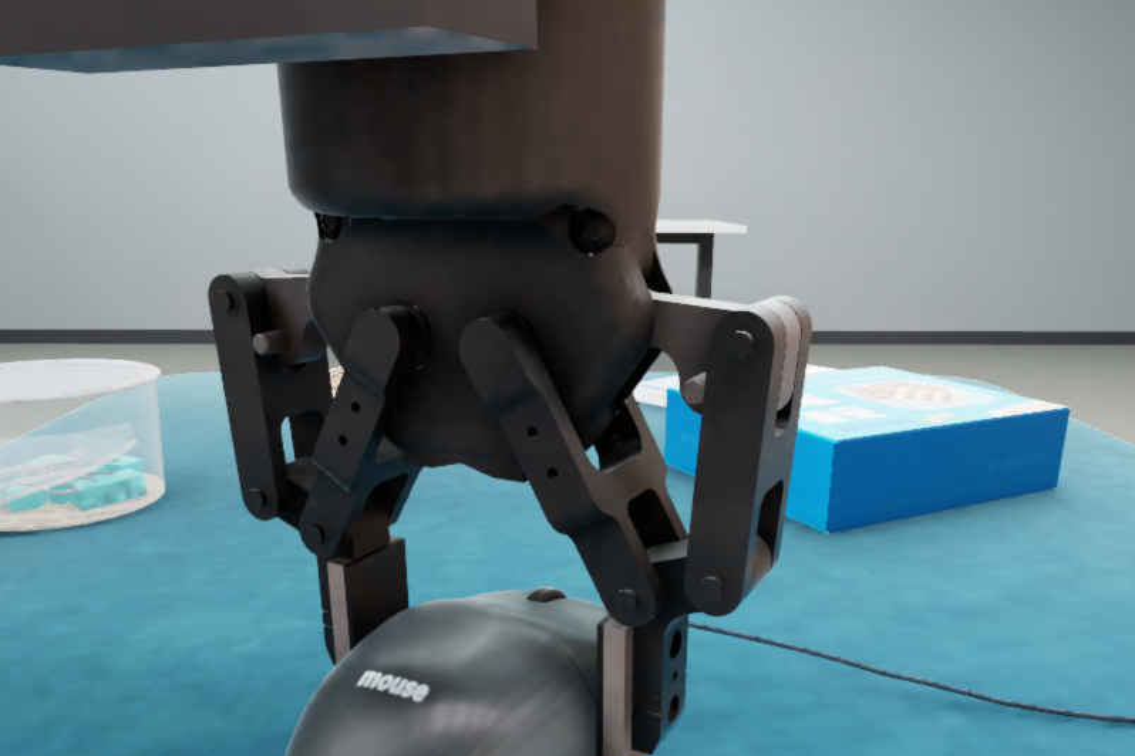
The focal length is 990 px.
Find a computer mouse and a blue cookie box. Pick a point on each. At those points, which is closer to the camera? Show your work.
Computer mouse: pixel (403, 755), depth ~ 19.5 cm
Blue cookie box: pixel (849, 435), depth ~ 45.6 cm
Depths: 19.5 < 45.6
Closer: computer mouse
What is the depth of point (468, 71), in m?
0.16
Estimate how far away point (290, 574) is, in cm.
40.8
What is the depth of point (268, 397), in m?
0.23
